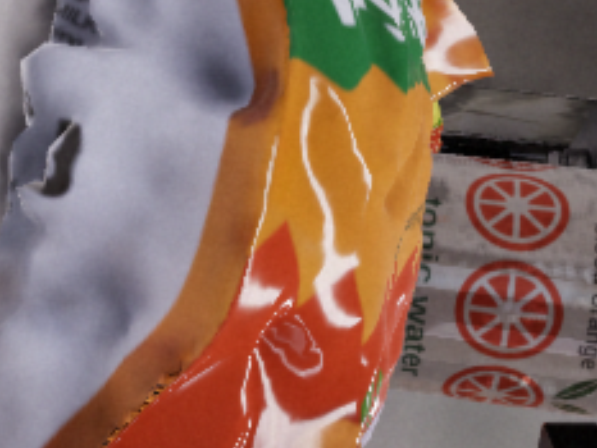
Tell me the distance from the camera to the point at [188, 308].
1: 31.8 cm
2: 17.4 cm
3: 9.5 cm
3
Tell me the distance from the camera to the point at [295, 431].
1: 66.9 cm
2: 36.4 cm
3: 19.8 cm
4: 10.8 cm
4
Tell me the distance from the camera to the point at [357, 380].
1: 5.1 cm
2: 24.4 cm
3: 2.3 cm
4: 11.2 cm
4
Tell me the distance from the camera to the point at [272, 75].
1: 9.7 cm
2: 23.9 cm
3: 37.5 cm
4: 15.3 cm
1
Tell me the distance from the camera to the point at [34, 144].
1: 6.9 cm
2: 10.6 cm
2
Tell me the distance from the camera to the point at [124, 152].
1: 10.1 cm
2: 5.8 cm
1
What's the range from the camera to the point at [301, 32]?
1: 5.7 cm
2: 9.5 cm
2
Measure the point at [272, 75] to the point at [301, 32], straight line.
0.5 cm
